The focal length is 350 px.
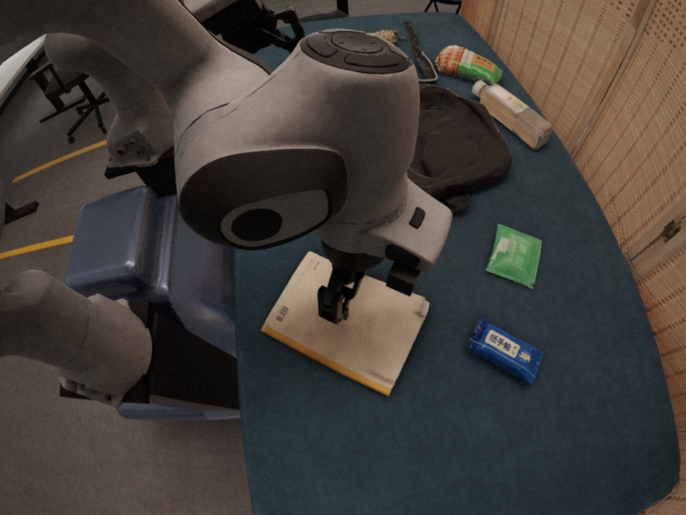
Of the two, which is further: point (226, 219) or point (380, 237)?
point (380, 237)

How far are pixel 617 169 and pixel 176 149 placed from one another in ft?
2.803

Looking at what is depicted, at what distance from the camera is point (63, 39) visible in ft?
1.112

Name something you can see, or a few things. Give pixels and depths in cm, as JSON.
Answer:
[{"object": "green flat packet", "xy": [520, 263], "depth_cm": 51.0}, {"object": "plastic bottle", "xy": [524, 121], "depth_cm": 60.7}, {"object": "blue tissue pack", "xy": [527, 363], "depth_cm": 41.9}]

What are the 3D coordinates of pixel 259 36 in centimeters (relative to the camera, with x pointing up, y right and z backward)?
(30.0, -11.3, -39.8)

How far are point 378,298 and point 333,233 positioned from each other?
230 millimetres

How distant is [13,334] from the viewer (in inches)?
9.19

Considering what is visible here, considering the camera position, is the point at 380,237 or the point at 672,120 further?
the point at 672,120

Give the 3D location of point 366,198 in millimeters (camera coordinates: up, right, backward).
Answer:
(43, 17, -251)

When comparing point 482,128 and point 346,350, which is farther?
point 482,128

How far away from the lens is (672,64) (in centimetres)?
37.1

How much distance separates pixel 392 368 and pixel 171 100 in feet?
1.338

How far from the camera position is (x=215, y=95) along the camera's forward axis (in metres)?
0.209

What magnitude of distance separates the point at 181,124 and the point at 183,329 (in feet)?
1.633

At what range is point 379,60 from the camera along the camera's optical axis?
0.561 ft

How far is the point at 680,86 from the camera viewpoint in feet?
1.177

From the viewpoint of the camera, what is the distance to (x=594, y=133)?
742 mm

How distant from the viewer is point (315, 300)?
511 mm
